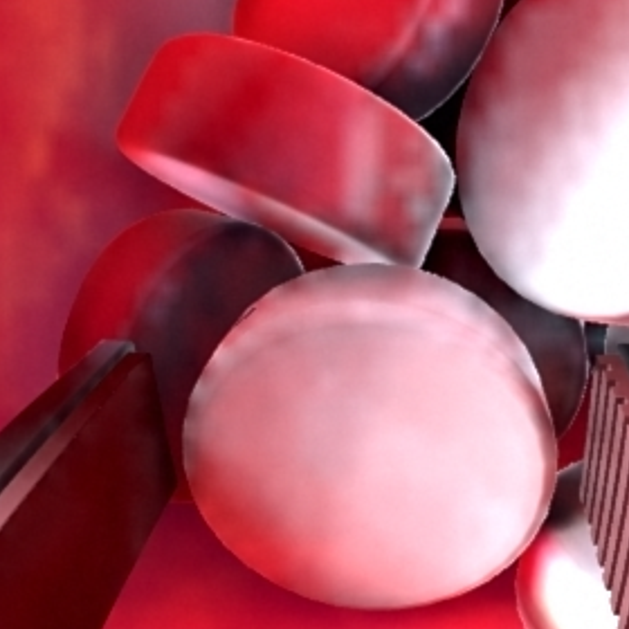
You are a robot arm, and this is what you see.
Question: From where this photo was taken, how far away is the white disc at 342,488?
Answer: 8.5 cm.

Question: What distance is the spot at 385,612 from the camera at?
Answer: 9.4 cm.

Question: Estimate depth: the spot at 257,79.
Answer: 7.6 cm.

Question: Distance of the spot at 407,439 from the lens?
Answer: 8.0 cm.

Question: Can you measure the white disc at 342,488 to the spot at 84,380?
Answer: 3.4 cm.

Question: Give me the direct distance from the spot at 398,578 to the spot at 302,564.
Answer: 1.4 cm.

